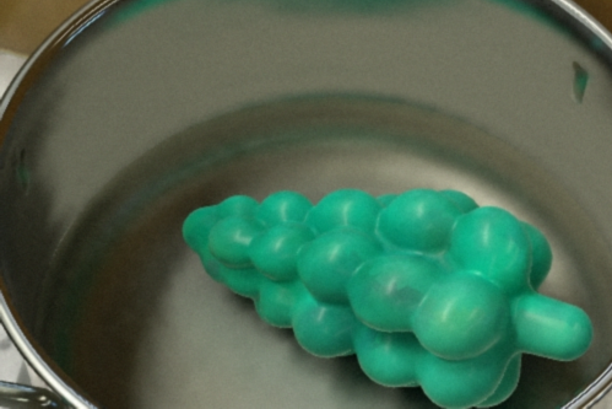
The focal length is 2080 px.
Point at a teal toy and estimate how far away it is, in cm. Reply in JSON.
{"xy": [432, 286], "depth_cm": 38.6}
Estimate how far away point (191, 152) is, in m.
0.44
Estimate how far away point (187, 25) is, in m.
0.42
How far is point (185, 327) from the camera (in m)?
0.42
